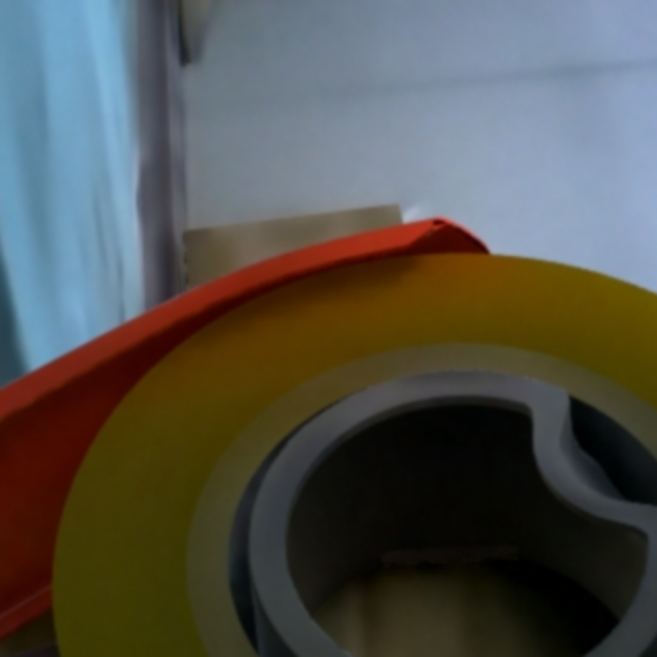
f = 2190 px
the surface at (48, 245) to the surface at (386, 78) straight line (m)	0.78
the surface at (275, 70) z distance from camera (m)	1.69
the surface at (224, 157) vs the surface at (413, 443) nearer	surface at (413, 443)
the surface at (48, 245) distance from lens (m)	0.93
Distance (the surface at (413, 443), the surface at (224, 157)) (m)	1.25
deeper object, the surface at (85, 275) vs the surface at (386, 78)	surface at (386, 78)
the surface at (560, 232) camera depth (m)	1.55
